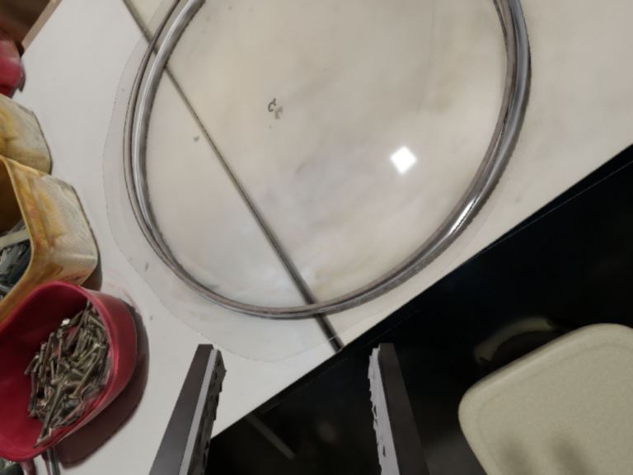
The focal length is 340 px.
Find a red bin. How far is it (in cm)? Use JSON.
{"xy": [63, 298], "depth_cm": 38.1}
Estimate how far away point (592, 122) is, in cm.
23.1
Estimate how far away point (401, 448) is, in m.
0.086
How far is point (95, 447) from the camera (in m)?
0.384
